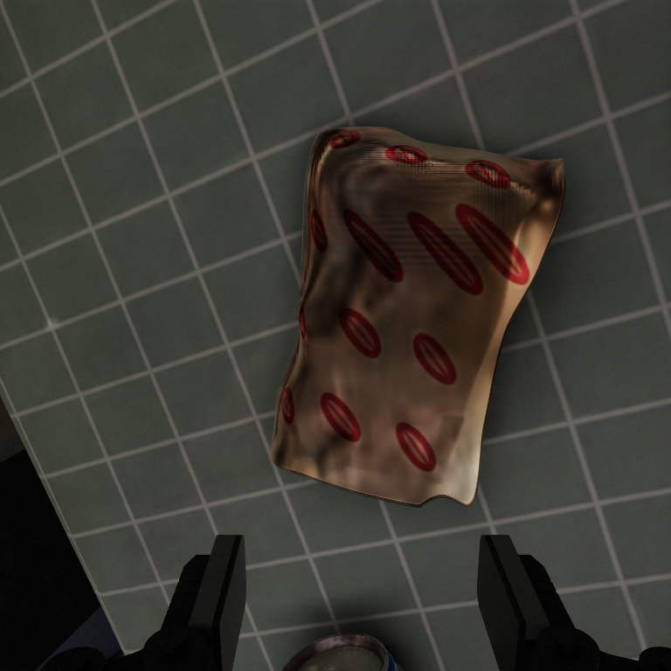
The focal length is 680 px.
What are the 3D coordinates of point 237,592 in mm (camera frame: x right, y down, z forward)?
(-24, 64, 168)

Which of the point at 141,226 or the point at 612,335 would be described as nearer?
the point at 612,335

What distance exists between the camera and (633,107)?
0.843 ft

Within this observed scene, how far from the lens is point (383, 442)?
0.28 meters

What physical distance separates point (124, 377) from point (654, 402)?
0.26m

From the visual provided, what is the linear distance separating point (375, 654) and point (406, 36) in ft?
0.93

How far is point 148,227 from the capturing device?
0.33 m

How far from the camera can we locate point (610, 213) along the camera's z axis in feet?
0.88

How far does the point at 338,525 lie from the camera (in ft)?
1.11

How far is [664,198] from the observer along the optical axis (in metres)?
0.26

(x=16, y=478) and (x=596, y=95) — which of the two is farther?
(x=16, y=478)

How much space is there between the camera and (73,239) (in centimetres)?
34.5

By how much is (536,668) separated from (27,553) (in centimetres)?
46.0

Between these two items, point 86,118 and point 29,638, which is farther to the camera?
point 29,638

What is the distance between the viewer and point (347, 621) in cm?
35.1

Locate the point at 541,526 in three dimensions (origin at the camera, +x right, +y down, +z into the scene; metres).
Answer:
(0.093, 0.087, 0.307)

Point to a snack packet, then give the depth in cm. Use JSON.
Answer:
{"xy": [378, 328], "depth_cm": 26.8}

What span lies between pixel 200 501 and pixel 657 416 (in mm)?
228
